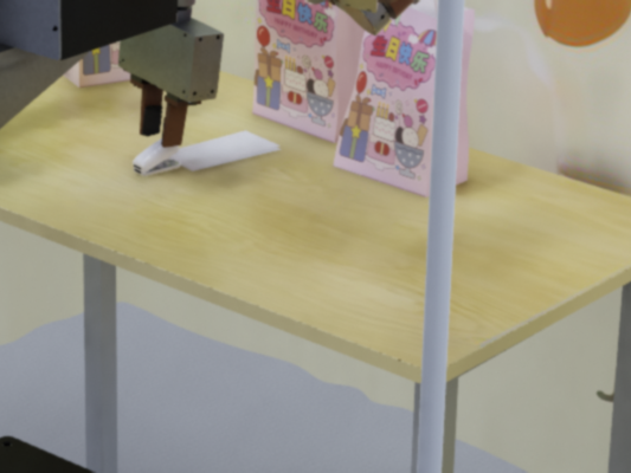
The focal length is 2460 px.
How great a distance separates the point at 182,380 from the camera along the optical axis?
164.38 inches

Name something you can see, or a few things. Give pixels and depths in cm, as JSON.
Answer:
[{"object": "white paper slip", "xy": [226, 147], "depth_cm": 309.9}, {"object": "white stapler", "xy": [149, 156], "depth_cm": 300.6}]

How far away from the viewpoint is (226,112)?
10.601 feet

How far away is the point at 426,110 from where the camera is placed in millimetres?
2939

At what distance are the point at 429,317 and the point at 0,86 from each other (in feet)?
2.066

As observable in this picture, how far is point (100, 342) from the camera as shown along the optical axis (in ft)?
11.710

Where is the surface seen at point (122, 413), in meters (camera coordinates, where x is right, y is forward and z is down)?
(-0.318, 4.055, 0.291)

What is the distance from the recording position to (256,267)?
2.760m

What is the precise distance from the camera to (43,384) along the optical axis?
4.145 metres

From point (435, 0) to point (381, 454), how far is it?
3.890 feet

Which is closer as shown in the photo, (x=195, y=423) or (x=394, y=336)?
(x=394, y=336)

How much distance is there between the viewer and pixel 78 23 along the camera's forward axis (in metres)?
2.499

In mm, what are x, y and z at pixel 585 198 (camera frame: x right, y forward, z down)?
(326, 2980, -46)

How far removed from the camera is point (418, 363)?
2.540 meters

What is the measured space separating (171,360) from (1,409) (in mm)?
337

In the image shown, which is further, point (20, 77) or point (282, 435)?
point (282, 435)

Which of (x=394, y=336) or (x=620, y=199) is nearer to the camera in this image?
(x=394, y=336)

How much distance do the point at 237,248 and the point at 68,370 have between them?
56.90 inches
